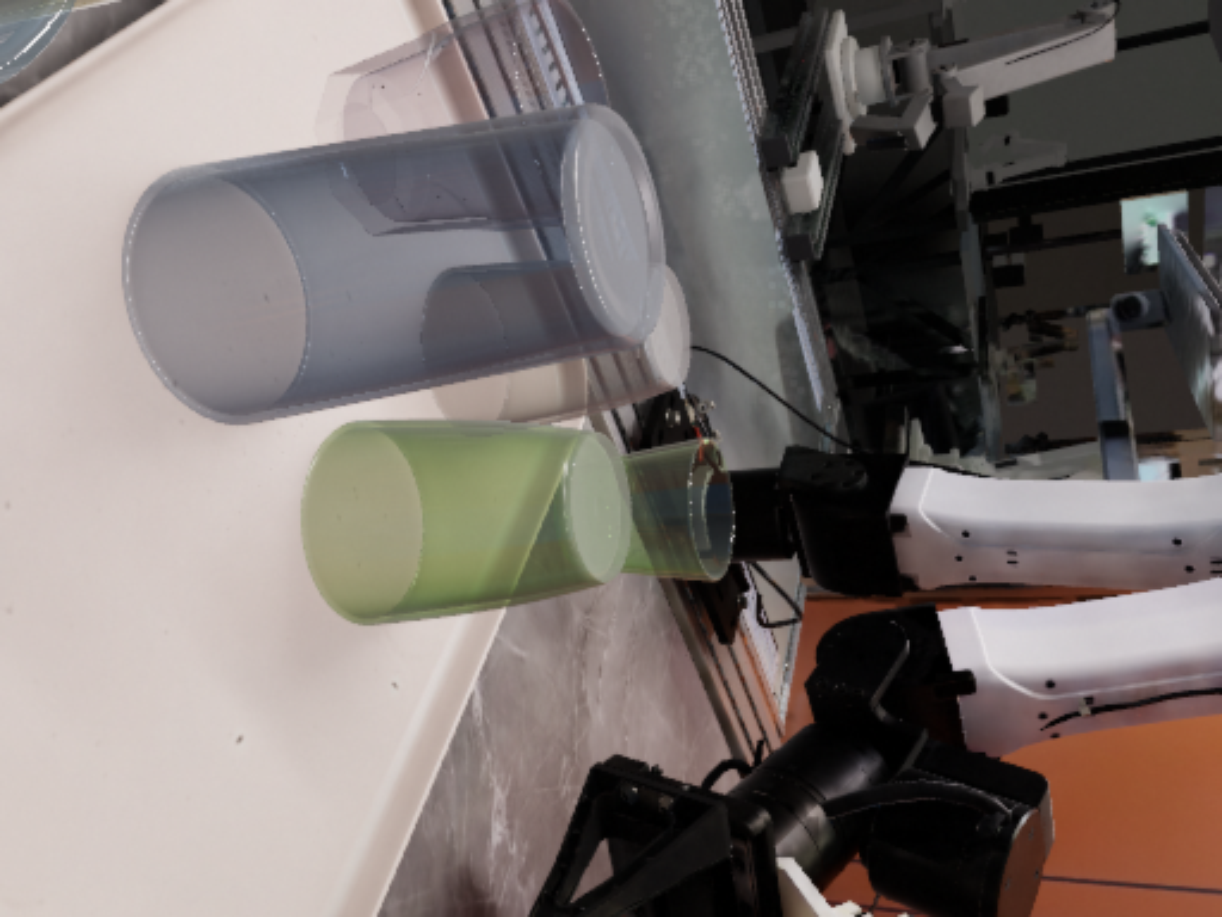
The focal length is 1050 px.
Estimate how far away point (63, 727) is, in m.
0.274
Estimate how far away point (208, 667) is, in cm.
32.1
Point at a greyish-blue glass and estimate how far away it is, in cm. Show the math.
Position in the image: (299, 247)
Edge pixels: (126, 310), (661, 221)
Size in the image = sqrt((661 - 126)^2 + (310 - 221)^2) = 542 px
Real size ≈ 15.5 cm
Distance = focal length * real size / size in the image = 1050 * 15.5 / 542 = 30.0 cm
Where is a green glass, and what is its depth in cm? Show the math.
Position in the image: (476, 552)
Edge pixels: (300, 525), (632, 511)
Size in the image = sqrt((632 - 300)^2 + (525 - 511)^2) = 332 px
Real size ≈ 11.6 cm
Distance = focal length * real size / size in the image = 1050 * 11.6 / 332 = 36.7 cm
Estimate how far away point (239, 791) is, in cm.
32.9
